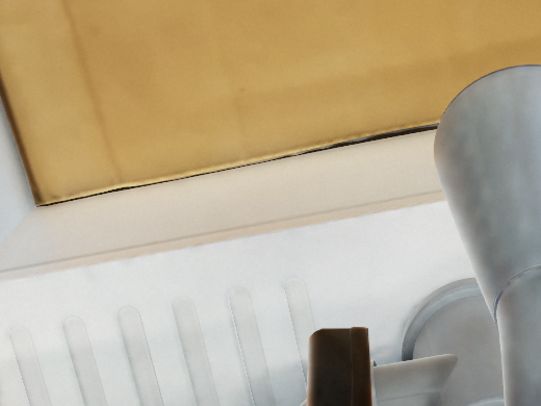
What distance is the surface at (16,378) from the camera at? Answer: 0.426 m.
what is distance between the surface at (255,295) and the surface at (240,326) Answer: 0.012 m.
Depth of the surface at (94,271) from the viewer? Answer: 0.413 m.
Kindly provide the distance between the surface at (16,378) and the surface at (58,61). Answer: 0.125 m.
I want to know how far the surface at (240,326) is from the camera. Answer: 0.416 m.
